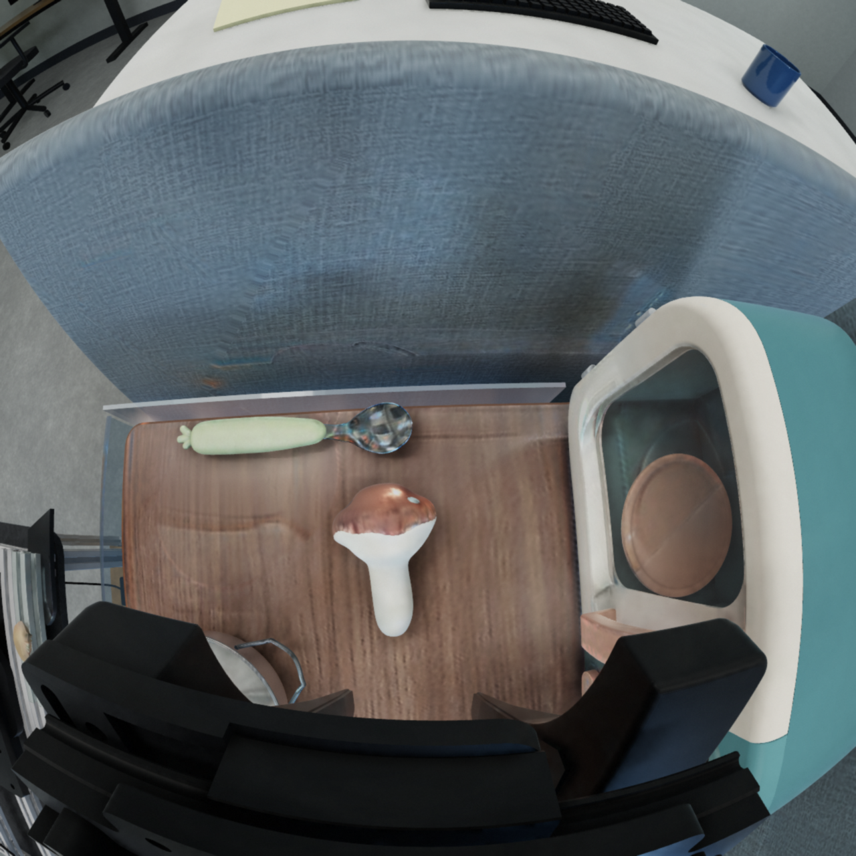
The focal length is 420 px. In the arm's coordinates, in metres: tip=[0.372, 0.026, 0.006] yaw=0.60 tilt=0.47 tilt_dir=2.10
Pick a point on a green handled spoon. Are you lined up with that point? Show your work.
Green handled spoon: pixel (233, 437)
Where the gripper would land: (409, 638)
Gap right in the image ~ -0.108 m
Gap up in the image ~ 0.113 m
Image right, in the arm's axes = (cos(yaw), sin(yaw)) = (cos(0.60), sin(0.60)) = (0.825, 0.565)
Image up, in the arm's axes = (-sin(yaw), cos(yaw)) = (-0.565, 0.825)
Move = gap right * image right + gap up * image up = -0.108 * (0.825, 0.565) + 0.113 * (-0.565, 0.825) = (-0.153, 0.032) m
New position = tip + move = (0.372, 0.026) + (-0.153, 0.032) = (0.219, 0.058) m
Length of the move = sqrt((-0.153)**2 + 0.032**2) = 0.156 m
Lined up (within 0.02 m)? 0.156 >= 0.02, so no
